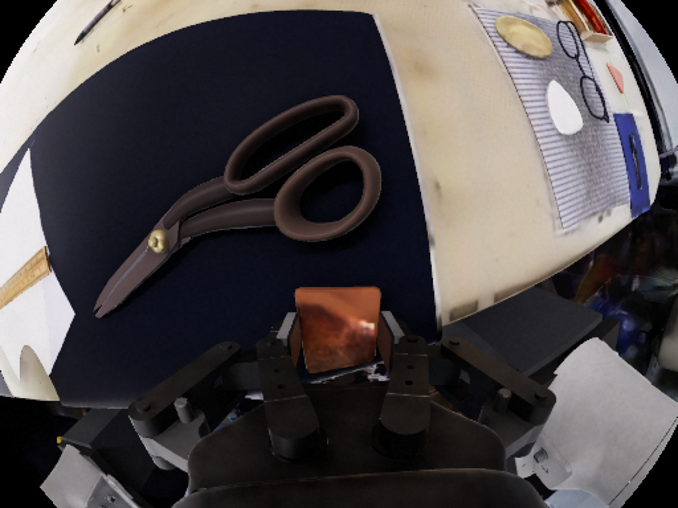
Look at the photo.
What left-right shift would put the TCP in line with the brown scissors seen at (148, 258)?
Left: 13.3 cm.

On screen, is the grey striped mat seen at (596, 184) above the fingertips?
Yes.

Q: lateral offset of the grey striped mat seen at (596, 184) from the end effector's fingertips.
Right: 25.6 cm.

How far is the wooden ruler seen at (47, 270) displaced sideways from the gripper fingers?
Left: 31.2 cm.

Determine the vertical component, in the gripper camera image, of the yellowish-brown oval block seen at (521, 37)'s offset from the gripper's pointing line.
Up: 23.7 cm.

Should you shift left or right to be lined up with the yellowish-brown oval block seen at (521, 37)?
Right.

